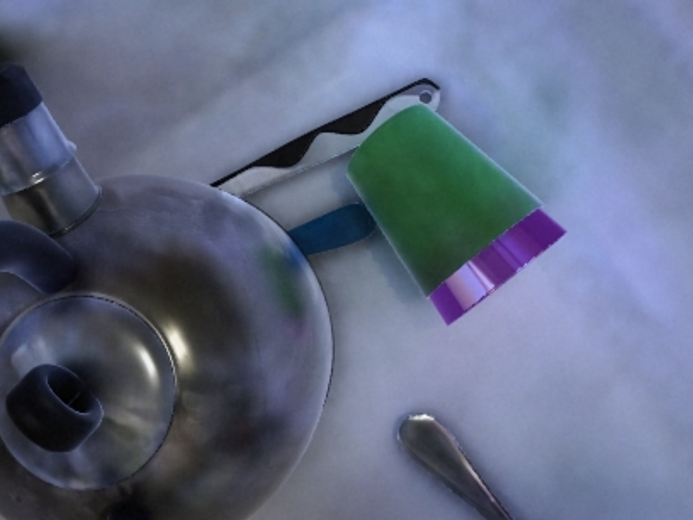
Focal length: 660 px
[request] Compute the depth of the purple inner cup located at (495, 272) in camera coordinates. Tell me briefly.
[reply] 31.3 centimeters or so.
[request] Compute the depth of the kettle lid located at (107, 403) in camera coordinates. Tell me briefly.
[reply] 24.2 centimeters or so.
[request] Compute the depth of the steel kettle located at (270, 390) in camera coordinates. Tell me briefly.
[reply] 27.2 centimeters or so.
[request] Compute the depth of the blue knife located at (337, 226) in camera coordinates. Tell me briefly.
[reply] 38.0 centimeters or so.
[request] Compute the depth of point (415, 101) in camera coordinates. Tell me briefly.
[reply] 38.5 centimeters or so.
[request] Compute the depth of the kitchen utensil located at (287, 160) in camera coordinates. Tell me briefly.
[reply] 38.3 centimeters or so.
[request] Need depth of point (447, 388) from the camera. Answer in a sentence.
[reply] The camera is 38.5 centimeters from point (447, 388).
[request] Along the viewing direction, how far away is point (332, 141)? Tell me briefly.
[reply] Depth: 38.4 centimeters.
